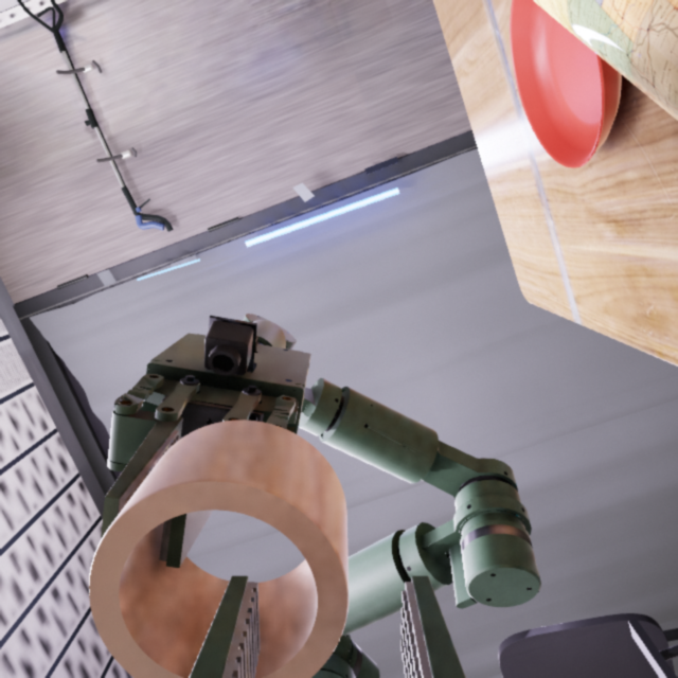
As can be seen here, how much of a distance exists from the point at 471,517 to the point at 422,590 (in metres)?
0.440

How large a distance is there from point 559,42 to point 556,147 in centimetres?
9.2

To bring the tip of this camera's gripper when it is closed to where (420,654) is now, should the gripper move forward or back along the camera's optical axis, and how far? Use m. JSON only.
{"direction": "back", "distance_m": 0.029}

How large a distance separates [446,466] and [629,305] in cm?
25.1

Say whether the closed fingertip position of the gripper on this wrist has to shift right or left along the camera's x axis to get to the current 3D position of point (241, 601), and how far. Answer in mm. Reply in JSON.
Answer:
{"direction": "left", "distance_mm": 23}

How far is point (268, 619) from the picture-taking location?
0.660ft

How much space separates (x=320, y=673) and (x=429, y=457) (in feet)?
0.946

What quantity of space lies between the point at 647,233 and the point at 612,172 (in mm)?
67

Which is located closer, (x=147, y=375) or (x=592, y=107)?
(x=147, y=375)

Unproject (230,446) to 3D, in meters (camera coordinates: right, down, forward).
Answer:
(-0.036, 0.035, 0.185)

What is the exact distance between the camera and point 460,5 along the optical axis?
740 mm

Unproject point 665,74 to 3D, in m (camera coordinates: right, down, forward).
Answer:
(0.146, -0.118, 0.250)

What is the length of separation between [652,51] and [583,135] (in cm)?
29.4

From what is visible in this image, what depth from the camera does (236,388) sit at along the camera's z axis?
1.070ft

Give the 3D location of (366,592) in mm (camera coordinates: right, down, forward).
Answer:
(30, 279, 615)

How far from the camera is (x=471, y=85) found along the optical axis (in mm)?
808

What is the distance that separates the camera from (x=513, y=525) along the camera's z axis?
54.2 cm

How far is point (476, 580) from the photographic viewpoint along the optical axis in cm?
51.9

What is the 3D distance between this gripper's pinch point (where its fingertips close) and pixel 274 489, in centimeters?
3.8

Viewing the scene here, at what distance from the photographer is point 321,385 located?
0.563m

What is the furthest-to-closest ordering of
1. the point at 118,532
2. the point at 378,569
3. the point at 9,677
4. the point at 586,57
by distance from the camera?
the point at 9,677, the point at 378,569, the point at 586,57, the point at 118,532

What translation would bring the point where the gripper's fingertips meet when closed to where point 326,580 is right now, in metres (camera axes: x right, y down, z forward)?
(-0.001, -0.006, 0.009)

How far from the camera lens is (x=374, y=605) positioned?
2.015 feet

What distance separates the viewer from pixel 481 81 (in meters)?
0.763

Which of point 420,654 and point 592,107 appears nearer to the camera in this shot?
point 420,654

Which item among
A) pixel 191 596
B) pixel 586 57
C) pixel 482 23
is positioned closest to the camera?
pixel 191 596

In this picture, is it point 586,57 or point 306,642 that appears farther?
point 586,57
